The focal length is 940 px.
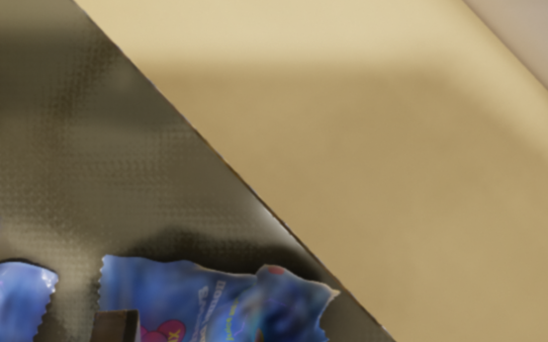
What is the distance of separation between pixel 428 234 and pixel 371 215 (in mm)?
26

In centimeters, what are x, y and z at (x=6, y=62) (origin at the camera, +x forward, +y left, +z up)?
(24.4, 7.0, 2.8)

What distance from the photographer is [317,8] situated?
41.3 cm

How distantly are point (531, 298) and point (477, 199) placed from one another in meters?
0.049

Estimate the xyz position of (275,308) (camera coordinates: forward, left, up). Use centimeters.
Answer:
(22.4, 0.0, -3.3)

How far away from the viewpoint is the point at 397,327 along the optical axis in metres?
0.414

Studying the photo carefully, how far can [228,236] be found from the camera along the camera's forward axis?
0.246 metres

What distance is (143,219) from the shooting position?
24.5 centimetres

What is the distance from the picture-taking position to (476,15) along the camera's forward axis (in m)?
0.415

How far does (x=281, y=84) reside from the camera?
412mm

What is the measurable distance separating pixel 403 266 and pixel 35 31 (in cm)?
22.2

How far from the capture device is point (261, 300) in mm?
221

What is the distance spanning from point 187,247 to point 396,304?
0.189 meters

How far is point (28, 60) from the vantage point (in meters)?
0.244

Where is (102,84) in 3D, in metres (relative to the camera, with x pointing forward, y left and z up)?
(0.245, 0.045, 0.023)

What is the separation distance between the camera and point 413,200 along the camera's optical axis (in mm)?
414
